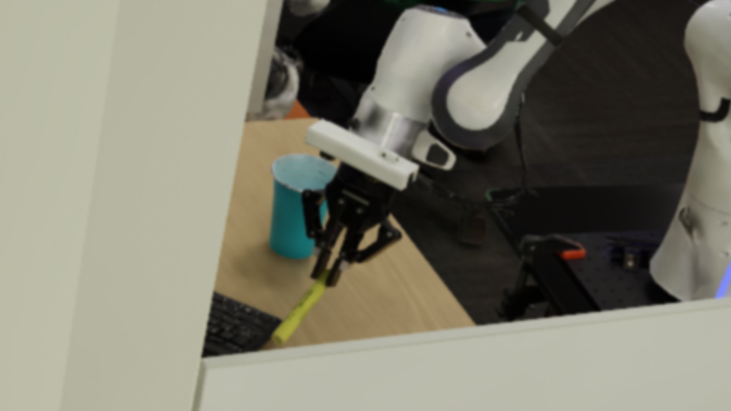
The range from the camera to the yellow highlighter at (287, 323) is 2.59 m.
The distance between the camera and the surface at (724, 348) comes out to 2.03 m.
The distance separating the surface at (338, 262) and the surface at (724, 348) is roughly 0.69 m.
